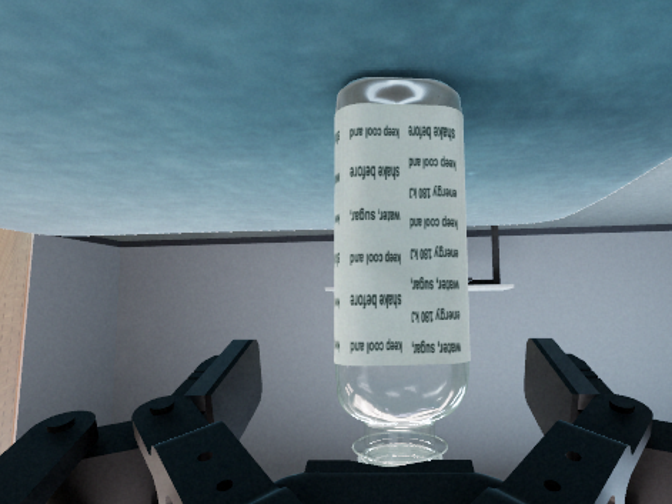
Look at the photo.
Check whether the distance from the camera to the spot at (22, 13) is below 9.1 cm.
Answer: no
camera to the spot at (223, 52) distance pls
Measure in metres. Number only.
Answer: 0.19
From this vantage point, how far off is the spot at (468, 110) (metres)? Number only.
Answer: 0.23
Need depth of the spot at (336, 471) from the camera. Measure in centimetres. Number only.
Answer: 8
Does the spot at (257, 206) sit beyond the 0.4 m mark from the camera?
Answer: yes
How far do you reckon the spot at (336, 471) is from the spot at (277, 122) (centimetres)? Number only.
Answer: 21
